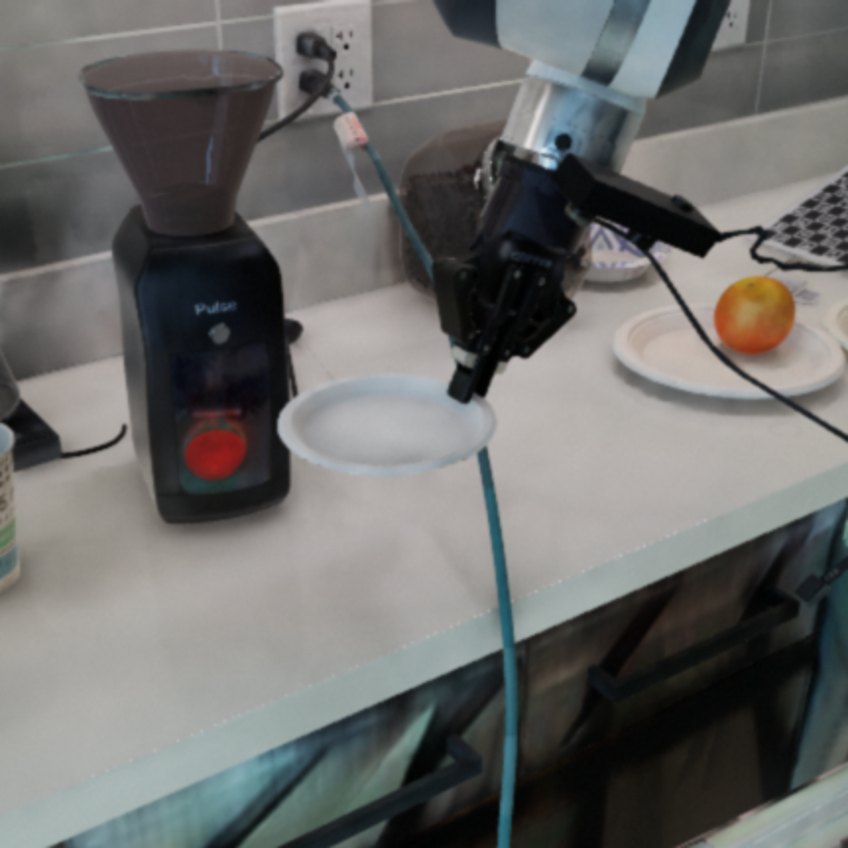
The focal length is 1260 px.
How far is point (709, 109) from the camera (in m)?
1.663
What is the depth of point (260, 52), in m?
1.277
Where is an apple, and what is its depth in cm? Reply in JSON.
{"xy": [768, 317], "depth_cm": 122.9}
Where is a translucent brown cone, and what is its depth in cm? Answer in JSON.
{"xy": [205, 71], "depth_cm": 88.8}
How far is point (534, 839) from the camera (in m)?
1.075
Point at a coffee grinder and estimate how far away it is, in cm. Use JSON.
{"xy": [223, 325], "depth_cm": 93.3}
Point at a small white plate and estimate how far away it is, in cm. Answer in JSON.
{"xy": [392, 412], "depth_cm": 94.0}
